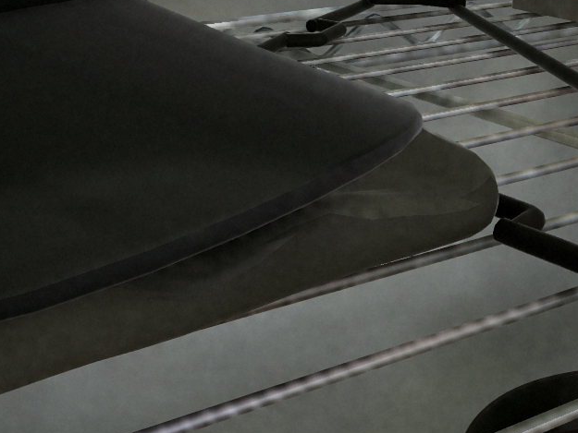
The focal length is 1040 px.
**Question:** Quick one: the wire rack near column 359, row 61 nearer the lens than the surface at column 411, row 415?
**Answer:** yes

**Question:** Which of these two is further from the camera: the surface at column 74, row 304, the surface at column 418, row 206?
**Answer:** the surface at column 418, row 206

**Question:** Tell me if the surface at column 290, row 220 is beyond 100 mm from the camera.
**Answer:** yes

**Question:** In this image, is the surface at column 163, row 63 over 300 mm away from the camera?
**Answer:** no

**Question:** I want to know how far the surface at column 319, row 141 is from the camera.
**Answer:** 143 mm

